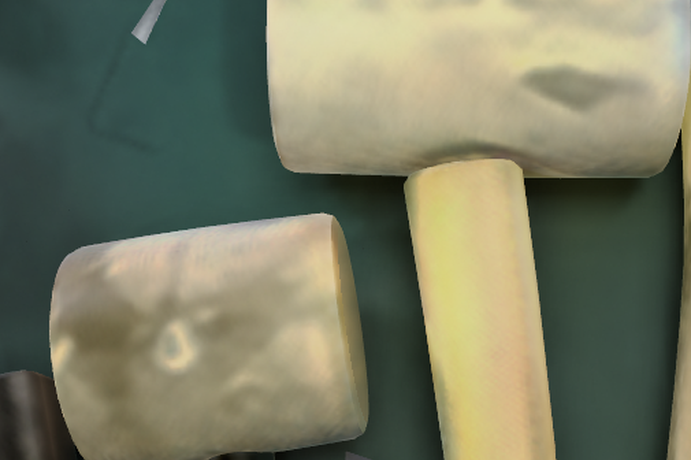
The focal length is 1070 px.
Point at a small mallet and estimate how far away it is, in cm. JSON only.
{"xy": [240, 355], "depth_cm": 19.9}
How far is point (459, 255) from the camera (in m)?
0.215
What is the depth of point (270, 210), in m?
0.253
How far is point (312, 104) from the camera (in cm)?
21.2
